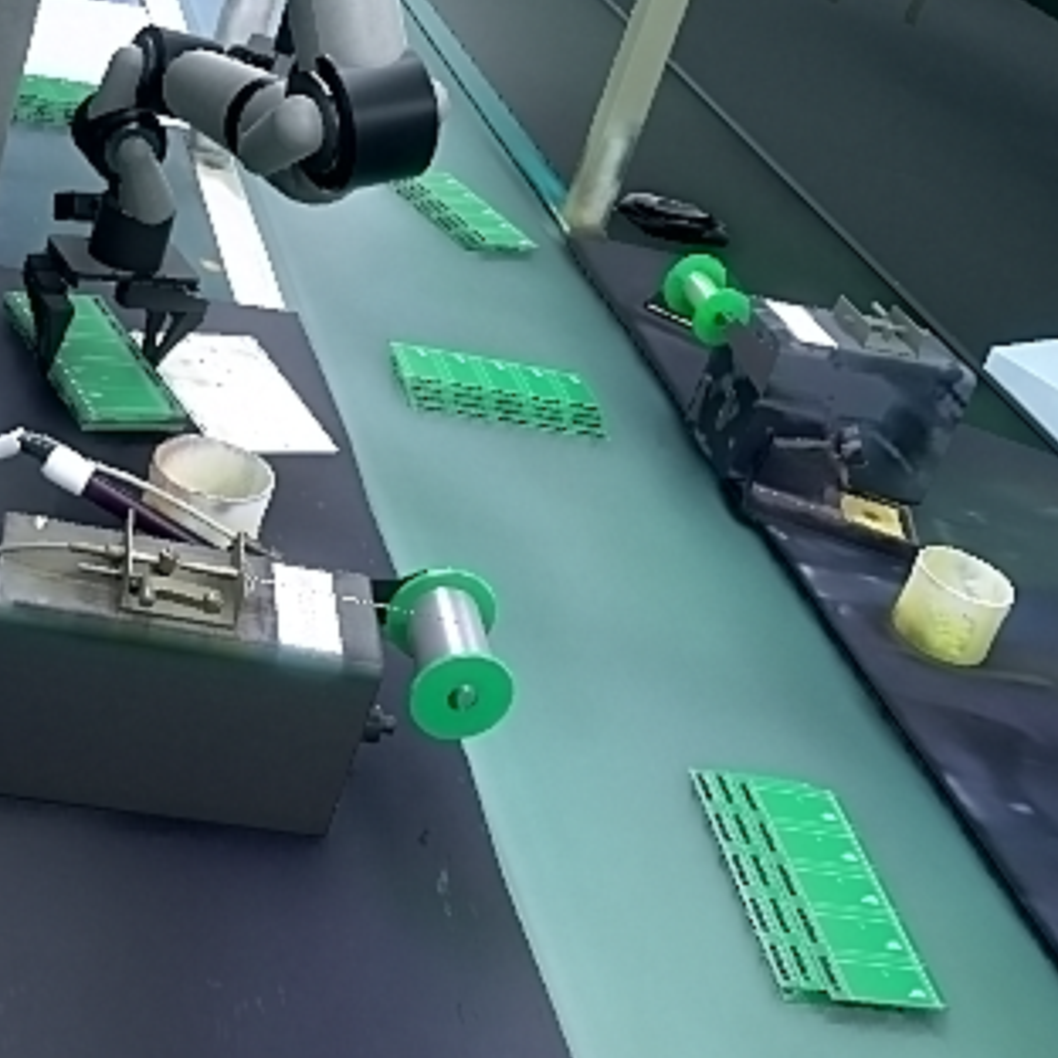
how far between the soldering iron stand near (815, 469) and the grey soldering machine near (144, 632)
(Unit: feet) Round it. -> 3 ft
Does the pot near (964, 629) measure less than 0.39 ft from side to side? -> Yes
Find the distance between the solder feeder near (910, 418) and the camera. (Unit: feet) Round it. -> 6 ft
